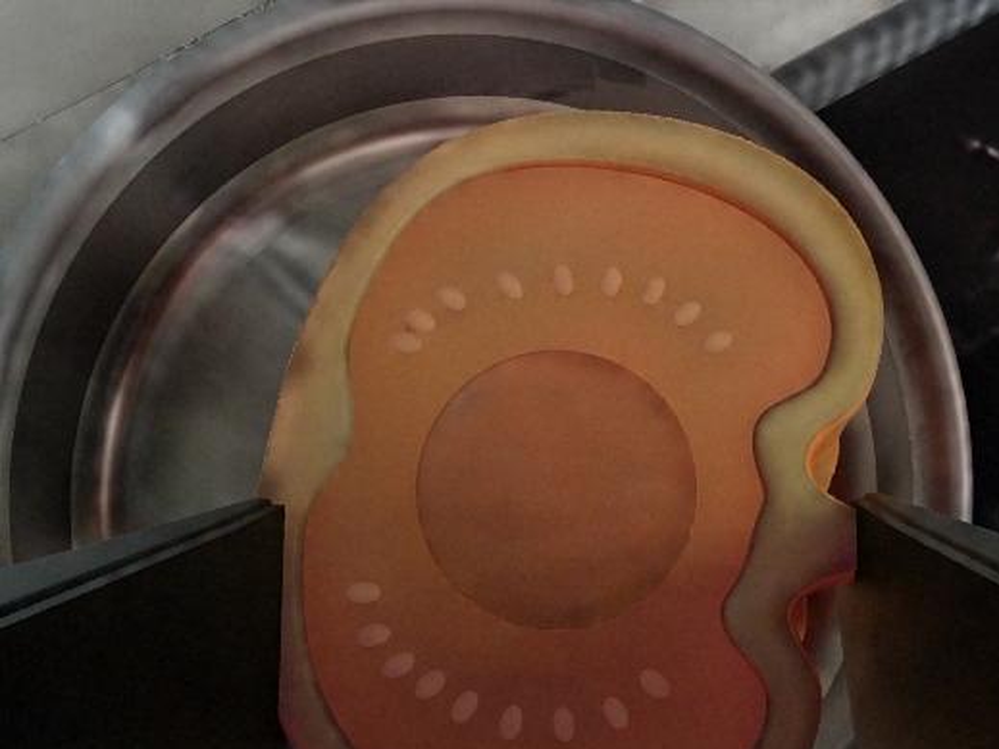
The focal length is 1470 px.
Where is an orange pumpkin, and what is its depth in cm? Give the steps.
Position in the image: (695, 301)
Edge pixels: (269, 440), (838, 440)
Size in pixels = 838 - 269 = 569 px
Real size ~ 4.5 cm
Depth = focal length * real size / size in pixels = 1470 * 4.5 / 569 = 11.6 cm
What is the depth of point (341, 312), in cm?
11.5
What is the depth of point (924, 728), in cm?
9.2
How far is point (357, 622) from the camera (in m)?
0.113
